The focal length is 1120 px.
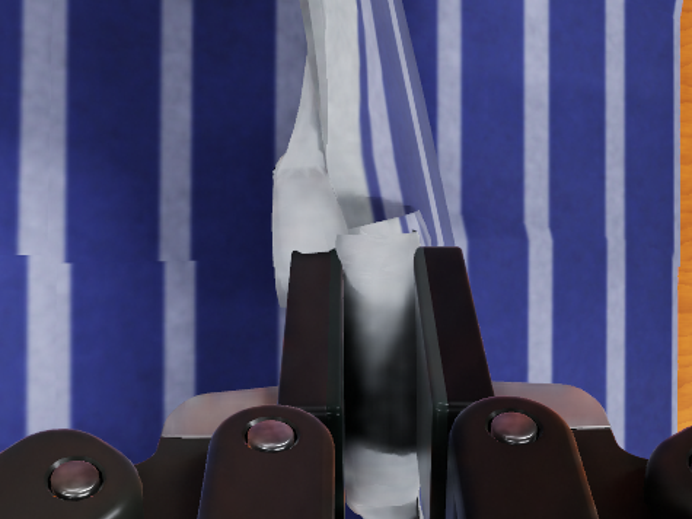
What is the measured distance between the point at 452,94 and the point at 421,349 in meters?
0.128

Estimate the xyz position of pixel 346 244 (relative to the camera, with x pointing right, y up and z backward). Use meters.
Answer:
(0.000, 0.002, -0.147)

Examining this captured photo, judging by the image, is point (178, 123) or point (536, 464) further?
point (178, 123)

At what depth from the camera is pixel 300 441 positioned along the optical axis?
10.7cm

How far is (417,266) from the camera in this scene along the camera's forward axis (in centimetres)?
14.4

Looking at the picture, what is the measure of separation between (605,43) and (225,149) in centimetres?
10.6

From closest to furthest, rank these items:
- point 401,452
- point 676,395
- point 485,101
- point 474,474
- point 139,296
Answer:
1. point 474,474
2. point 401,452
3. point 139,296
4. point 485,101
5. point 676,395

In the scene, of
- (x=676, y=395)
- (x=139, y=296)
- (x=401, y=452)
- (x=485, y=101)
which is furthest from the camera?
(x=676, y=395)

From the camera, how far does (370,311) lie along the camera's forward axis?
0.459 feet

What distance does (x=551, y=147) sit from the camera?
0.266 m

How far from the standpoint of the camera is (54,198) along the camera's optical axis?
0.210 metres

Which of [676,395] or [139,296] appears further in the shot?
[676,395]

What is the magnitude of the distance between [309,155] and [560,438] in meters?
0.072

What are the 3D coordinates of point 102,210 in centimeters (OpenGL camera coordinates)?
(-4.7, 0.9, -21.5)

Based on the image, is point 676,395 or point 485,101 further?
point 676,395

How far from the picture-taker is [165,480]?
112 millimetres

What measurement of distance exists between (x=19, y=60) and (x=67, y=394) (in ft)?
0.207

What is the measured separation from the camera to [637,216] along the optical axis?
28.3 centimetres

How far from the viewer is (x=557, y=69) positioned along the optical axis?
267mm

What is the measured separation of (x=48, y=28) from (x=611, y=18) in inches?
5.54

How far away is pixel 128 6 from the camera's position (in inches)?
8.50

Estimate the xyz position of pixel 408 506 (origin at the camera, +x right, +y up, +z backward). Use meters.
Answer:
(0.009, -0.035, -0.160)

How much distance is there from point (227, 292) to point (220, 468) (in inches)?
5.01
